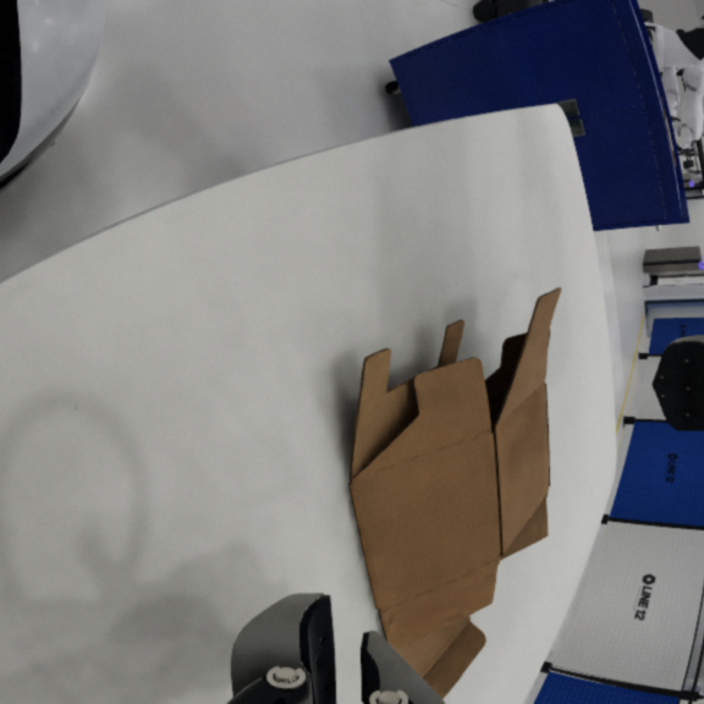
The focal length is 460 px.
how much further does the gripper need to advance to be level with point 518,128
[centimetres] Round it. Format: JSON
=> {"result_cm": 22}
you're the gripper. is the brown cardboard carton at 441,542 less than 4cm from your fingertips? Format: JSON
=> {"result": false}
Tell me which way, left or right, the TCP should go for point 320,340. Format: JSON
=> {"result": "left"}
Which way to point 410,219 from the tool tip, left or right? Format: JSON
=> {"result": "right"}
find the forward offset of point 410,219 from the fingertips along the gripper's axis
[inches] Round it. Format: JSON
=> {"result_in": 4}
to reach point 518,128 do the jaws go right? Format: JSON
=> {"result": true}
